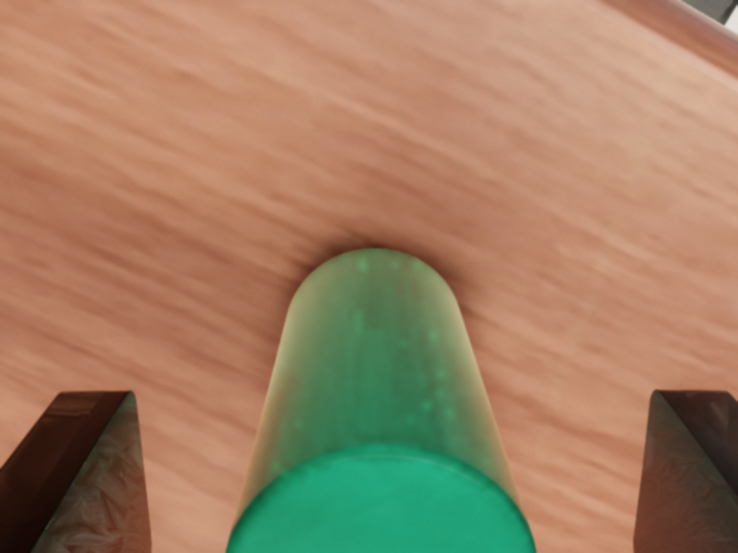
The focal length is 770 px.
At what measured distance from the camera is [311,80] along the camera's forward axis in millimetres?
116

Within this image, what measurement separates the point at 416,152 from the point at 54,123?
56mm

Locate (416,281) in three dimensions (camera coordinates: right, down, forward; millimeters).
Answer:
(7, 1, 112)

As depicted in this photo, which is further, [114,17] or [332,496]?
[114,17]

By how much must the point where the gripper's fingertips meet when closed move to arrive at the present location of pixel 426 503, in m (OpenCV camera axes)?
(0.003, 0.001, -0.018)

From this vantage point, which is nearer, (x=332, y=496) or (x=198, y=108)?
(x=332, y=496)

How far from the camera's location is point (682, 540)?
7.1 centimetres

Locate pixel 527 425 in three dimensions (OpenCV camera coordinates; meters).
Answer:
(0.028, 0.026, 0.136)

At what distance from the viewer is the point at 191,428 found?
0.135 meters

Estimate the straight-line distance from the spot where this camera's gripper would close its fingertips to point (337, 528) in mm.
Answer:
18

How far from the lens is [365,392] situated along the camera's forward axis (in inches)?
3.02

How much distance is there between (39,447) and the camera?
6.7cm

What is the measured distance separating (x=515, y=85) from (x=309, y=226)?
0.127ft

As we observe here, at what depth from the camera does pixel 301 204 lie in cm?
12.2

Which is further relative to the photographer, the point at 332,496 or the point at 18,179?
the point at 18,179

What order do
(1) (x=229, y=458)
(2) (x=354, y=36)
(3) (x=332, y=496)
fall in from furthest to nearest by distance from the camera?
(1) (x=229, y=458) → (2) (x=354, y=36) → (3) (x=332, y=496)

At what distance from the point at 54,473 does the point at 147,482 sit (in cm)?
7.9

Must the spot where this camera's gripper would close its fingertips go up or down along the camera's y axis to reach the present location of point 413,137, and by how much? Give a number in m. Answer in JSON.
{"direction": "up", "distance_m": 0.041}

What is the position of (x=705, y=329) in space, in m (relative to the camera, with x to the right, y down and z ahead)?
(0.057, 0.009, 0.130)

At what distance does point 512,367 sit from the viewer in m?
0.132

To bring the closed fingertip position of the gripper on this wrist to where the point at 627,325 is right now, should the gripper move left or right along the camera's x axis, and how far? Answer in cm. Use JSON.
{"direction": "right", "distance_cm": 4.1}

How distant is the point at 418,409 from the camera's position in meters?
0.074

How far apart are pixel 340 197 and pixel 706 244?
6.0 centimetres

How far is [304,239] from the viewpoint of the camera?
124mm

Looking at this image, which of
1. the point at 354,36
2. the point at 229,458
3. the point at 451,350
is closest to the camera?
the point at 451,350
